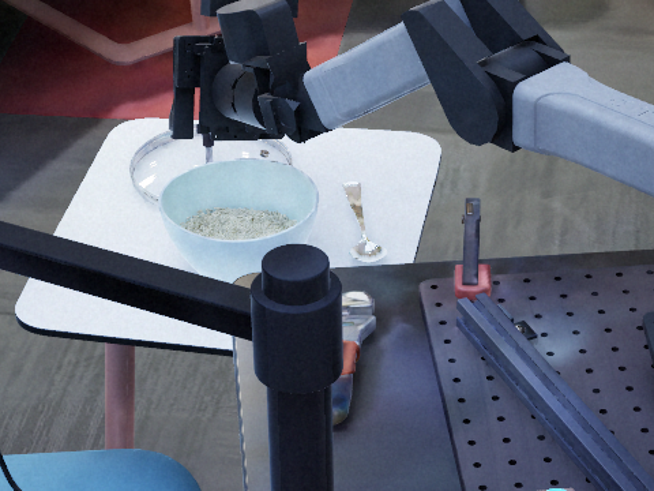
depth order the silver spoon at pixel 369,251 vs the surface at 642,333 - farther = The silver spoon at pixel 369,251
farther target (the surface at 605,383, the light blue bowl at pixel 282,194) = The light blue bowl at pixel 282,194
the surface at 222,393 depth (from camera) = 274 centimetres
